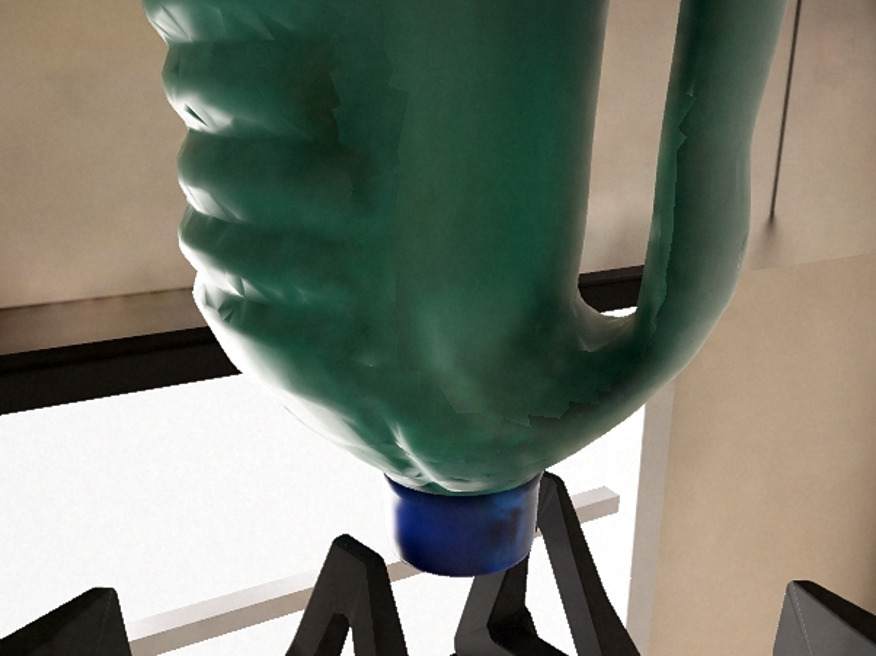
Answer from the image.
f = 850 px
Operator: how far the blue bottle cap located at (435, 530) from gripper fingers
Report lengths in centimetres.
Robot: 5.2 centimeters
Operator: Left/right offset of pixel (310, 80) with respect to the end effector (centimetres)?
Robot: 1.8 centimeters to the left
Operator: Determine how far the end effector tips are from pixel (575, 288). Report lengths in centimetres.
Robot: 7.5 centimeters
Operator: Along the approach vector, what's the offset from the TCP to pixel (310, 80) (centimetres)?
Robot: 2.6 centimeters
Operator: In the image, to point at pixel (310, 80), up or down for the end effector?
Robot: up
